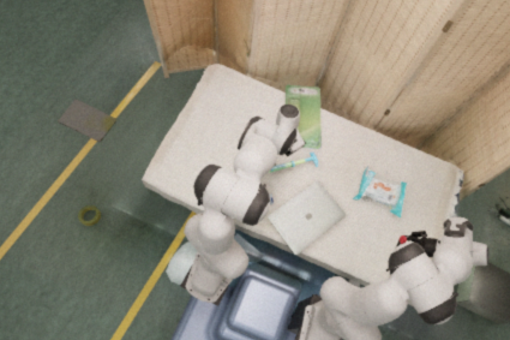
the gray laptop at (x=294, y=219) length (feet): 1.0
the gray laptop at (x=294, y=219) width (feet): 0.7
